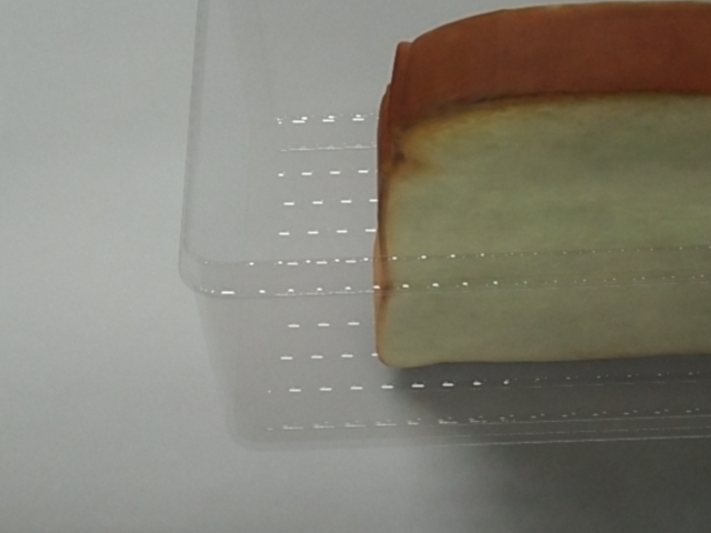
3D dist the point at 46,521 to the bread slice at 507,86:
15.4 cm
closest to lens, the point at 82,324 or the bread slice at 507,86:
the bread slice at 507,86
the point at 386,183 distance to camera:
91.9 cm
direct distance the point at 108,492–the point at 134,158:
11.9 cm
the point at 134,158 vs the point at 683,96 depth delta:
20.1 cm
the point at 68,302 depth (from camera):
103.7 cm
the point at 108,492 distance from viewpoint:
98.3 cm
